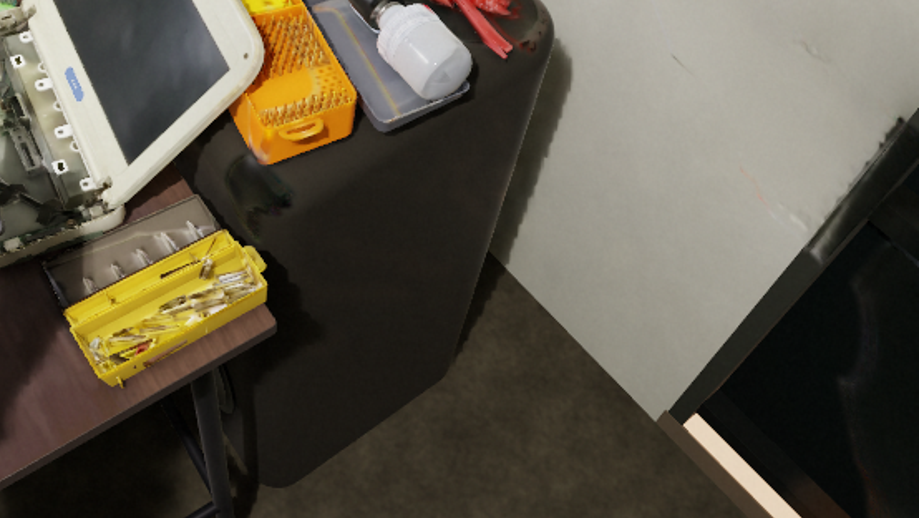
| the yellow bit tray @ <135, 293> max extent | 16.2 cm |
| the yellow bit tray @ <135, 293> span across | 7.4 cm |
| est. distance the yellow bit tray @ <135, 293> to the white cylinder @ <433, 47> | 32.4 cm |
